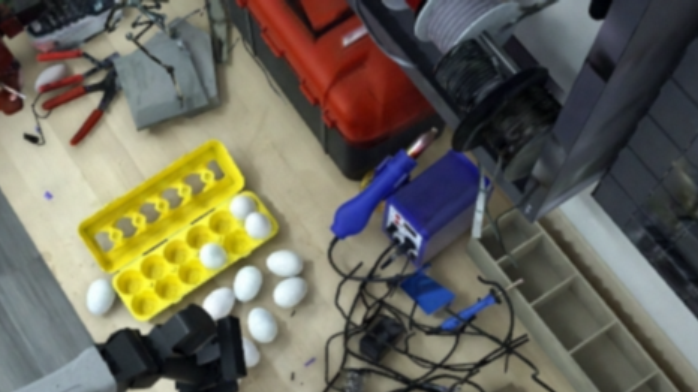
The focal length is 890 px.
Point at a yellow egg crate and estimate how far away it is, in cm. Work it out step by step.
Position in the image: (178, 274)
Edge pixels: (110, 273), (243, 185)
Apparent span = sqrt((243 - 110)^2 + (273 - 185)^2) = 159 px
Physical span: about 27.8 cm
Distance = focal length * physical span / apparent span = 890 * 27.8 / 159 = 155.6 cm
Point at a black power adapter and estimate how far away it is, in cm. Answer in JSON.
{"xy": [391, 335], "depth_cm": 146.9}
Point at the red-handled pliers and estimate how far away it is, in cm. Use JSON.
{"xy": [108, 95], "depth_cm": 166.9}
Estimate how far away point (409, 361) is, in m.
1.500
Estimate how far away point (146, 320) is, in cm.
153.3
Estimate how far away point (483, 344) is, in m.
1.507
